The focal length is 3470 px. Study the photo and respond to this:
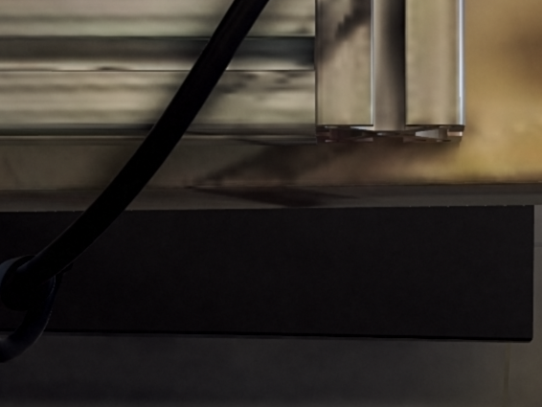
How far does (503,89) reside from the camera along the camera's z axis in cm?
90.5

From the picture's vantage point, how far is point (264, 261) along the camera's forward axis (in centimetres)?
156.2

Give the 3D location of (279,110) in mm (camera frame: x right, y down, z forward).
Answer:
(2, -23, 867)

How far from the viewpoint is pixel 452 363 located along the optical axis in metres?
1.648

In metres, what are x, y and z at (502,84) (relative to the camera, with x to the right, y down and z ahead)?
(0.060, -0.031, 0.905)

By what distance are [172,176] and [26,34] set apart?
60mm

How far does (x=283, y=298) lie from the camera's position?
1561 mm

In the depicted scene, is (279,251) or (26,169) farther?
(279,251)

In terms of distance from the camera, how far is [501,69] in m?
0.905

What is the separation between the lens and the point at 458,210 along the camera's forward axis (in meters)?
1.571

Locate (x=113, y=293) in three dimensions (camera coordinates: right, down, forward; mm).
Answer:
(-71, 41, 1560)

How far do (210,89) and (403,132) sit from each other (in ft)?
0.191

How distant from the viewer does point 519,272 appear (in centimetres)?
157.0

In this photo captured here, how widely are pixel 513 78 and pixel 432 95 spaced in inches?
1.75

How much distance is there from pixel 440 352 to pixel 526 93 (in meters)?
0.751

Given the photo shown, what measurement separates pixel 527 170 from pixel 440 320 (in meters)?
0.666

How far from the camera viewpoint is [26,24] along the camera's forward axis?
871mm

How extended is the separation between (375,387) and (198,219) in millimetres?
142

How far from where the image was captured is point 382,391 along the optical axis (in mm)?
1647
